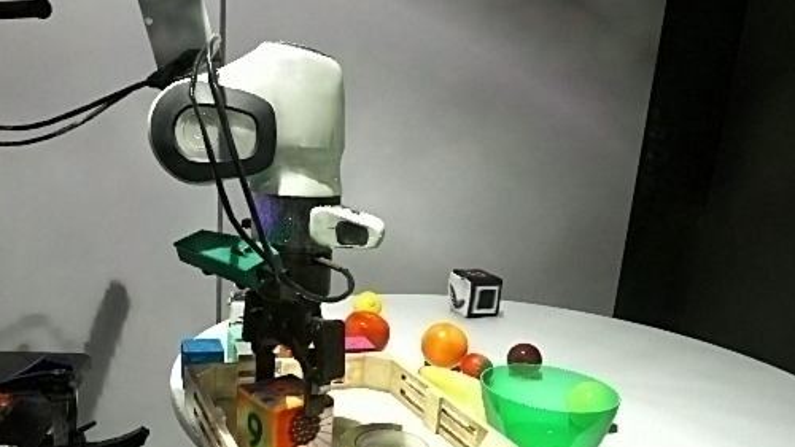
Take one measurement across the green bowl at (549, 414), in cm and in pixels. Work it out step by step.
Real size: about 13.3 cm
Edge pixels: (485, 415), (615, 415)
Size in pixels = 615 - 485 = 130 px
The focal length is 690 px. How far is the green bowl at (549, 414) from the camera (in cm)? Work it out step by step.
Depth = focal length * real size / size in pixels = 690 * 13.3 / 130 = 70.6 cm
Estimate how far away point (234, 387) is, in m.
0.880
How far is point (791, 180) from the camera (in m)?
1.387
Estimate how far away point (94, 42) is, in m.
1.447
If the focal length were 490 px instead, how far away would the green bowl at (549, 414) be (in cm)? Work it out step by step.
Depth = focal length * real size / size in pixels = 490 * 13.3 / 130 = 50.1 cm
